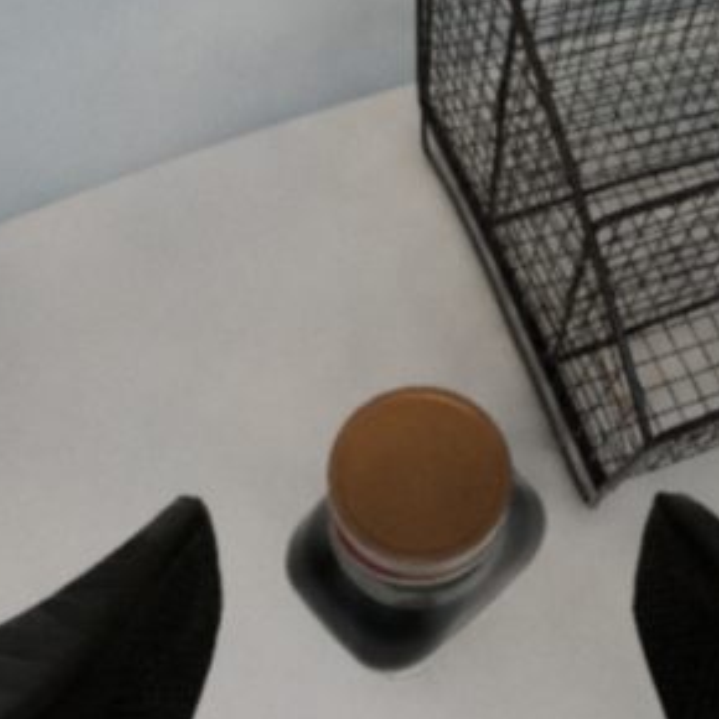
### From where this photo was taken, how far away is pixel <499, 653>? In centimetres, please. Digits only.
34.9

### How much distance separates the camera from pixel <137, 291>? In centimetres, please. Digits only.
43.3

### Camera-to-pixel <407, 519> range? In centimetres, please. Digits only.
13.4

